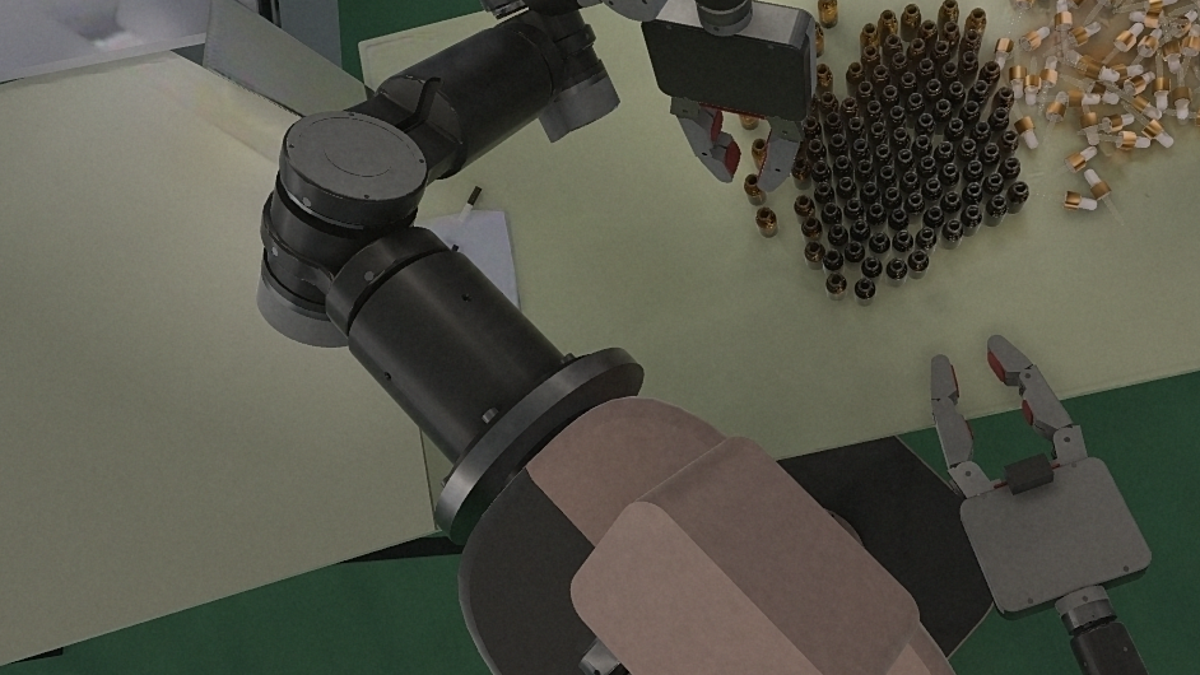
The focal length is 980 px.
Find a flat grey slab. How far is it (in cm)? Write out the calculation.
Pixel: (243, 50)
Edge pixels: (256, 95), (294, 38)
Apparent span = √((294 − 256)² + (95 − 38)²) = 69 px
Actual span ≈ 8.4 cm
Distance from the camera = focal length × actual span / apparent span = 980 × 8.4 / 69 = 119.3 cm
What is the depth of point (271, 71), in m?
1.210
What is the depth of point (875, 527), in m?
1.536
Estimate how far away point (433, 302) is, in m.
0.635
